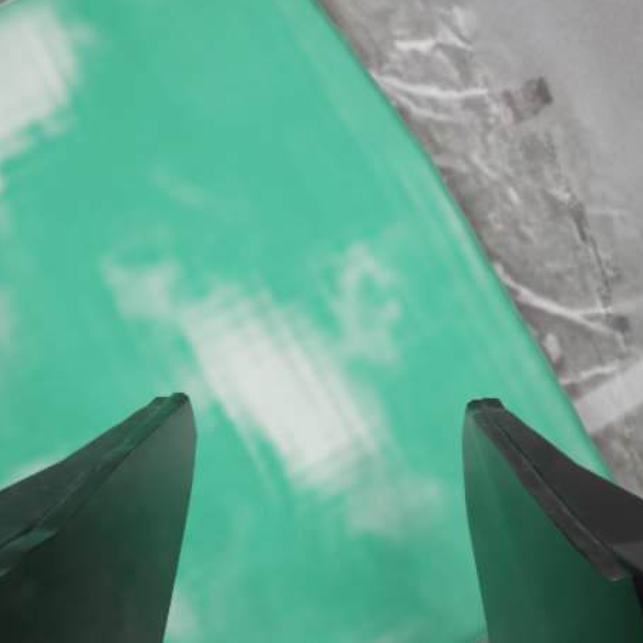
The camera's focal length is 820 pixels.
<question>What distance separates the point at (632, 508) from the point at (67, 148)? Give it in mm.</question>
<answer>201</answer>
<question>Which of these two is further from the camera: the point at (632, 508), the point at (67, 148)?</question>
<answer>point at (67, 148)</answer>
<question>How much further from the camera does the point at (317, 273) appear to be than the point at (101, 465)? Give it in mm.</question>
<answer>151</answer>
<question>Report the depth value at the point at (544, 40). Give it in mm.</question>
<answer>272</answer>
